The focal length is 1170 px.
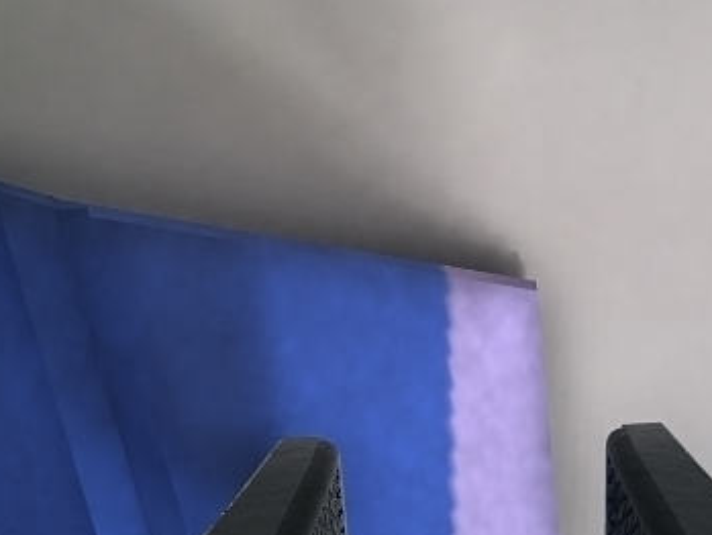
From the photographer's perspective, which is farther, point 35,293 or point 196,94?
point 196,94

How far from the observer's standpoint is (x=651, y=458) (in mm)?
108

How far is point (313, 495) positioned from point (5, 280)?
47 mm

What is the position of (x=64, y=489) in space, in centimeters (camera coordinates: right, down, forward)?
(-3.4, 2.6, 13.9)

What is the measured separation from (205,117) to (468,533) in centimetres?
6.4

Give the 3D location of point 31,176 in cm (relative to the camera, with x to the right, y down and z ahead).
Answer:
(-4.4, -1.2, 16.3)

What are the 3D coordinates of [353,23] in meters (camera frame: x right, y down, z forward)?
(0.000, -0.031, 0.149)

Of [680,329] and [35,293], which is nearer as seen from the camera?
[35,293]

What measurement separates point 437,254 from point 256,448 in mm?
37

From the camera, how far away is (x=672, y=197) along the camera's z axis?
0.482ft

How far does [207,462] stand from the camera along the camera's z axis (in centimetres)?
13.3

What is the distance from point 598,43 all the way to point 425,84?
23 mm

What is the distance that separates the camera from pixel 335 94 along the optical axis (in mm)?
152

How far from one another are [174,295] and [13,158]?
46 millimetres

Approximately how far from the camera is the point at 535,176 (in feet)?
0.491

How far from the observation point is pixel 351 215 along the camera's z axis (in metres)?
0.155

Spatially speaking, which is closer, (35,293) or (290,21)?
(35,293)

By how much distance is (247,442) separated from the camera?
0.441 feet

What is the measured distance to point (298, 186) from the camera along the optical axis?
0.156 m

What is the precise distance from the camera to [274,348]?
0.135 metres
